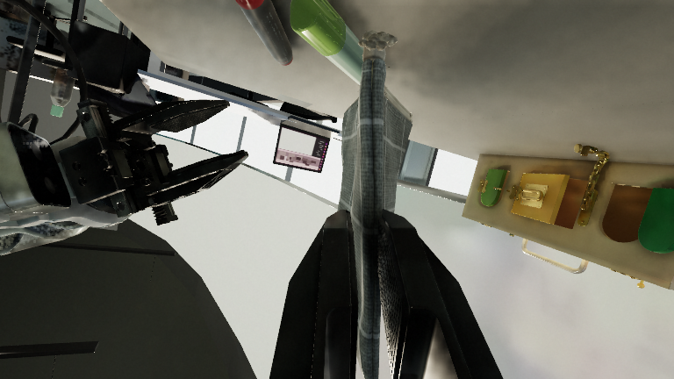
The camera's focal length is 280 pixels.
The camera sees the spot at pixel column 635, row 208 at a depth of 41.6cm.
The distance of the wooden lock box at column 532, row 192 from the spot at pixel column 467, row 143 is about 13.1cm.
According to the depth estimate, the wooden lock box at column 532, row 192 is 43.7cm from the camera.
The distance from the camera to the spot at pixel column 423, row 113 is 36.9cm.
